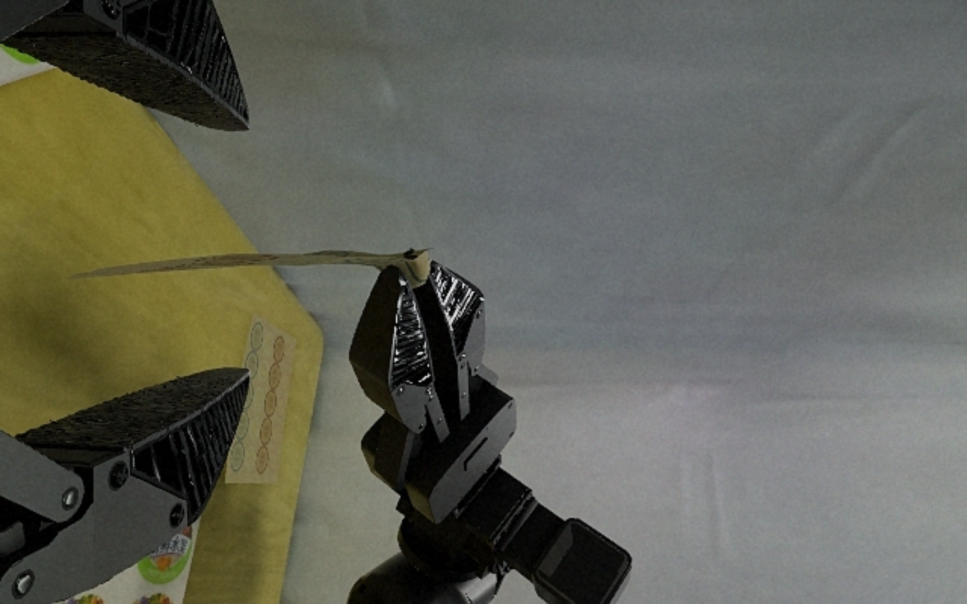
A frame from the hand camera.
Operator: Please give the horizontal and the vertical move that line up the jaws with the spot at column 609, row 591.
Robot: That's 13.4 cm to the right and 19.0 cm down.
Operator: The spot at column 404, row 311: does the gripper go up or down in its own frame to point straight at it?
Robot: For pointing at the spot at column 404, row 311, the required vertical shift in the gripper's frame is down.
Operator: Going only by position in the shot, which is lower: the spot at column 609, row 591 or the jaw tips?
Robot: In the shot, the spot at column 609, row 591 appears lower than the jaw tips.
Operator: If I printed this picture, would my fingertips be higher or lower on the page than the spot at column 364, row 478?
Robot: The fingertips are higher in the picture.
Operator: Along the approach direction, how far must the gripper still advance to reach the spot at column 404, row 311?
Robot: Estimated 6.5 cm.
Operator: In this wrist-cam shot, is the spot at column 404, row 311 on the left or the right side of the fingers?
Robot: Looks like right.
